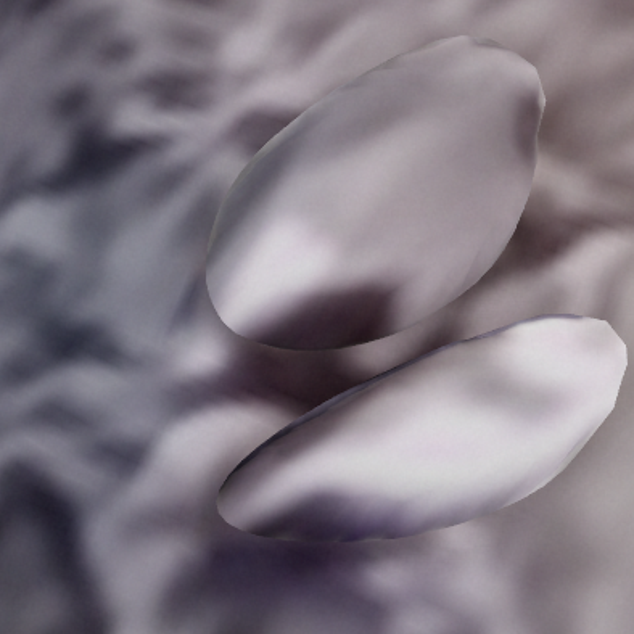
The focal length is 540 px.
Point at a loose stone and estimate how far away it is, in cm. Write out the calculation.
Location: (377, 448)
Edge pixels: (238, 527), (627, 360)
Apparent size = √((627 − 238)² + (527 − 360)²) = 423 px
Actual size ≈ 5.5 cm
Depth = focal length × actual size ÷ apparent size = 540 × 5.5 ÷ 423 = 7.0 cm
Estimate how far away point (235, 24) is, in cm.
10.0
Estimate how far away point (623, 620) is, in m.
0.078
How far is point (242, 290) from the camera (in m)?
0.079
